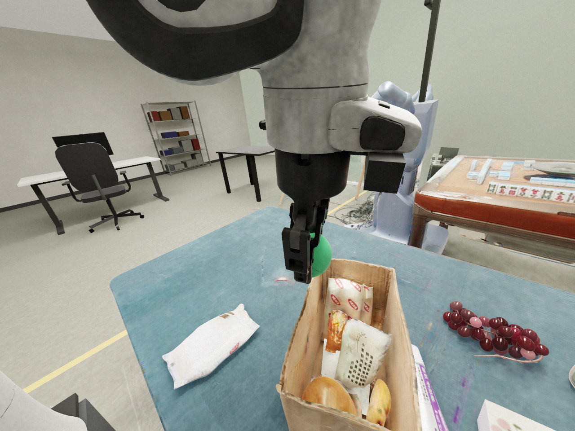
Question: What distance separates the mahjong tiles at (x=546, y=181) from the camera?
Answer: The depth is 1011 mm.

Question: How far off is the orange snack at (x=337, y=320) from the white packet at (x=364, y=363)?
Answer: roughly 75 mm

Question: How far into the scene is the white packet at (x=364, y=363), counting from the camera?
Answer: The depth is 315 mm.

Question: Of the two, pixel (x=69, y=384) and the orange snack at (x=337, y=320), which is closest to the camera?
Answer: That would be the orange snack at (x=337, y=320).

